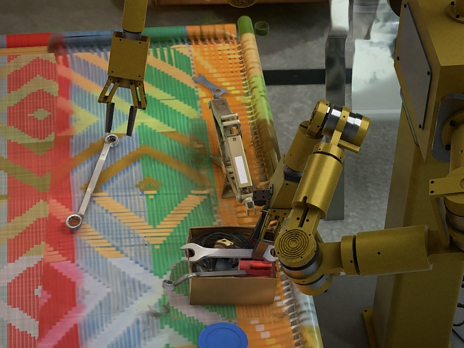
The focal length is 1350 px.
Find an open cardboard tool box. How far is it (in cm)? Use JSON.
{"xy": [254, 295], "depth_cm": 281.0}
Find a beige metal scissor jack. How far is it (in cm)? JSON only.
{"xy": [229, 151], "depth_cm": 298.6}
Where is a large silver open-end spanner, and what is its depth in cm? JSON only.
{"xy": [202, 251], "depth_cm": 281.8}
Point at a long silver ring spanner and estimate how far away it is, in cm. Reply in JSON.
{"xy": [82, 211], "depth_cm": 300.8}
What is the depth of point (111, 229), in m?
2.980
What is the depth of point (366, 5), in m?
3.625
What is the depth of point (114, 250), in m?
2.937
